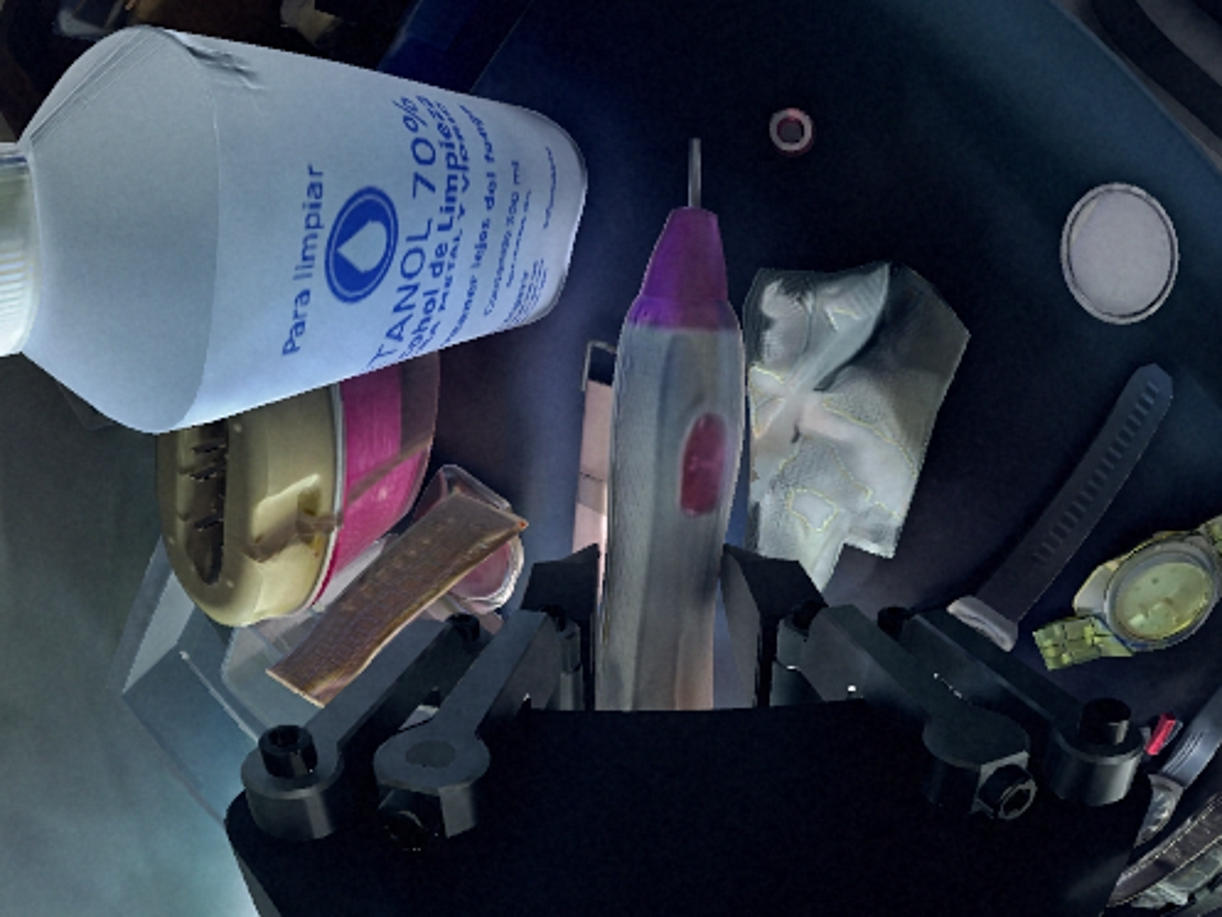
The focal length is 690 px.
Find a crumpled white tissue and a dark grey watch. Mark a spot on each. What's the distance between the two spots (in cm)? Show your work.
Crumpled white tissue: at (819, 485), depth ≈ 20.2 cm
Dark grey watch: at (1073, 507), depth ≈ 19.0 cm
Difference across the image ≈ 8.7 cm
Depth difference = 20.2 − 19.0 = 1.2 cm
Distance = √(difference across the image² + depth difference²) = √(8.7² + 1.2²) = 8.8 cm
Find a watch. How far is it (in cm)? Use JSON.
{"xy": [1183, 913], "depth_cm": 18.5}
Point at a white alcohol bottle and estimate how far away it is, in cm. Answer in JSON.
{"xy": [254, 205], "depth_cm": 8.9}
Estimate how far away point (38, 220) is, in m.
0.070
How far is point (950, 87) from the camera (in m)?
0.189
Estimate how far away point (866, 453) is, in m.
0.194
